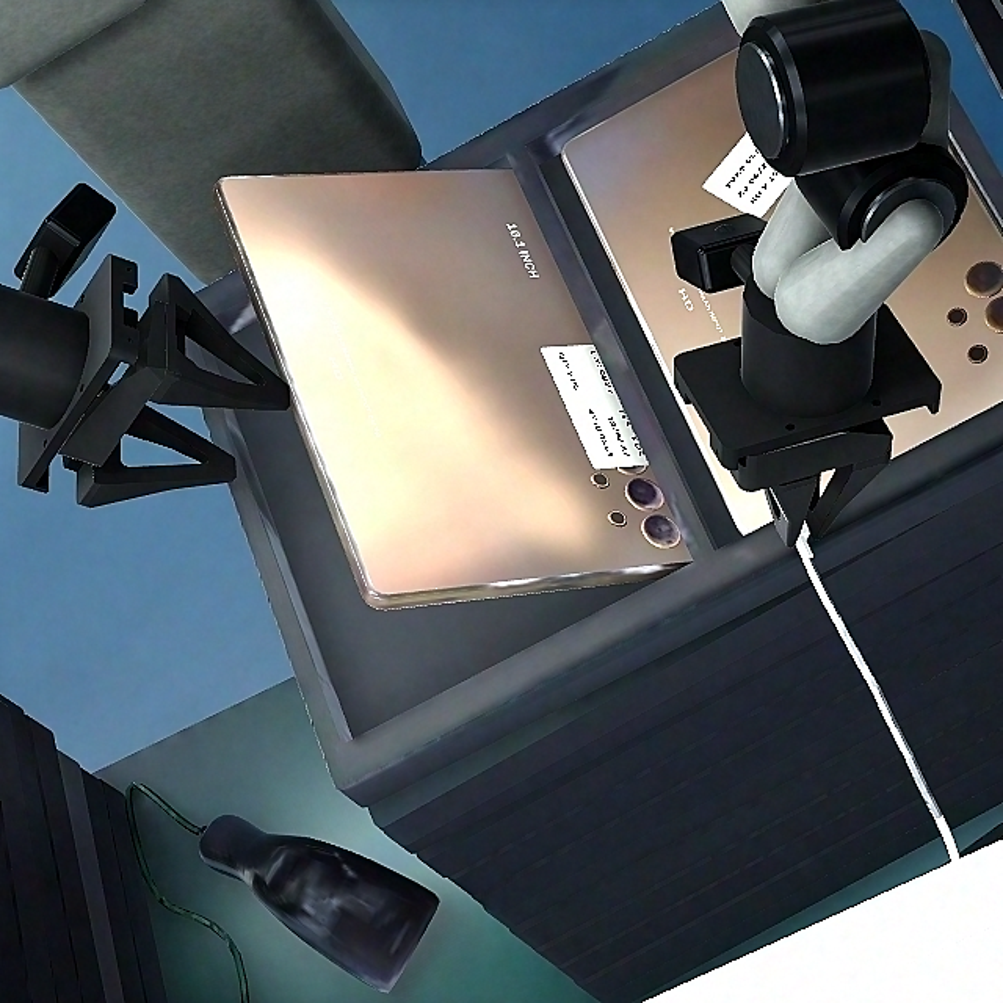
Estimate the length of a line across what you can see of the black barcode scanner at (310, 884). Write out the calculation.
Physical span ≈ 5.6 cm
Opposite edges: (286, 925), (334, 844)
Apparent span = √((334 − 286)² + (925 − 844)²) = 94 px
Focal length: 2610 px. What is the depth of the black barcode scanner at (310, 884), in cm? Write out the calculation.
Distance = focal length × physical span ÷ apparent span = 2610 × 5.6 ÷ 94 = 155.5 cm
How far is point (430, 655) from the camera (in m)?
1.279
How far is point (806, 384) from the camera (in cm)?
109.9
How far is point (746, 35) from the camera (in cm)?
102.2
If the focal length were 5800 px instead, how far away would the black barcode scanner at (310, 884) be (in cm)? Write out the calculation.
Distance = focal length × physical span ÷ apparent span = 5800 × 5.6 ÷ 94 = 345.5 cm
